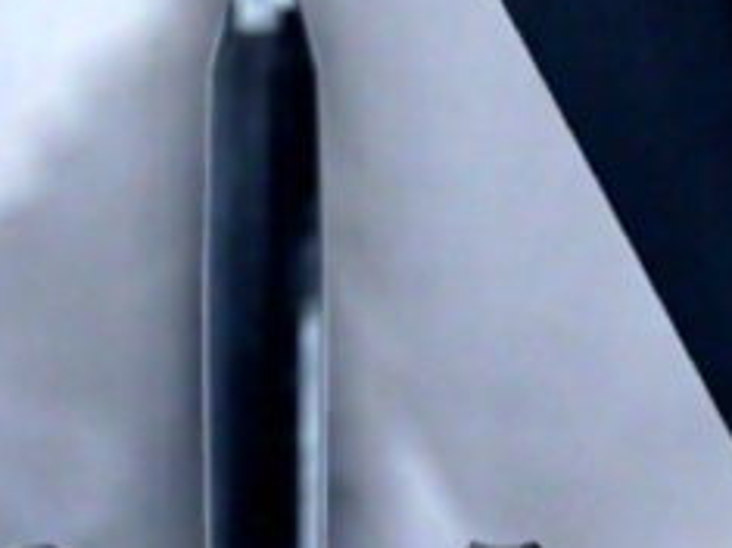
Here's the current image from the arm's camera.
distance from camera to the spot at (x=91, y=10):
12 cm
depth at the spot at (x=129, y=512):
13 cm
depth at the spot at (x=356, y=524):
13 cm
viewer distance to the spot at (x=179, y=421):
13 cm
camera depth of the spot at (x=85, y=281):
12 cm
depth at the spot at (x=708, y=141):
12 cm
